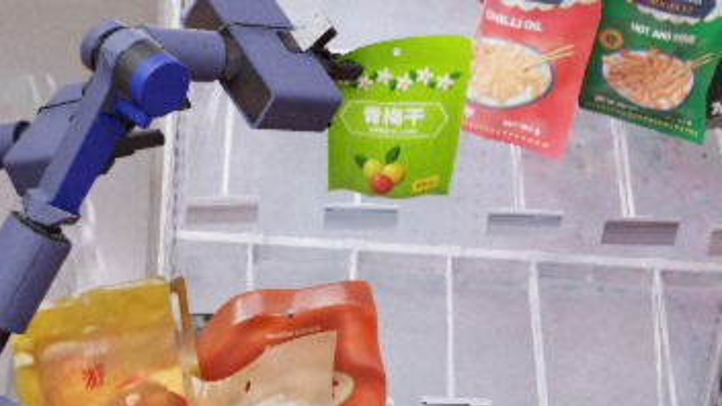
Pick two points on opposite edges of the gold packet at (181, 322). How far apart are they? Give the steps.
True span ≈ 10.2 cm
Opposite edges: (174, 279), (191, 375)
Span in pixels = √((191 - 174)² + (375 - 279)²) = 97 px
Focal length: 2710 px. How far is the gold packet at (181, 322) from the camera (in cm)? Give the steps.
Depth = focal length · true span / span in pixels = 2710 · 10.2 / 97 = 285.0 cm
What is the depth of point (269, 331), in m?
2.743
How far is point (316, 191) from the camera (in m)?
3.310
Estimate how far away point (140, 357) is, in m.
2.740
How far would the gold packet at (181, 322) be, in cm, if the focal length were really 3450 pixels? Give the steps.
Depth = focal length · true span / span in pixels = 3450 · 10.2 / 97 = 362.8 cm
